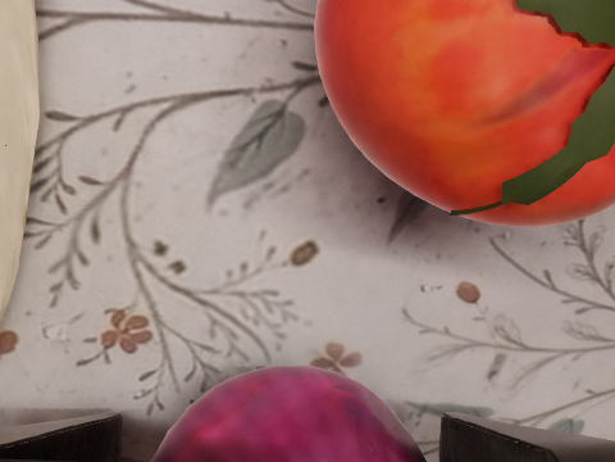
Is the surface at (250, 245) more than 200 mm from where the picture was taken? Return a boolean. False
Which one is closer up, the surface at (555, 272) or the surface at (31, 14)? The surface at (31, 14)
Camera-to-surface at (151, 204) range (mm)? 160 mm
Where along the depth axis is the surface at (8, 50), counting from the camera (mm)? 137 mm
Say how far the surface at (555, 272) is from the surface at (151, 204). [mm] 113 mm
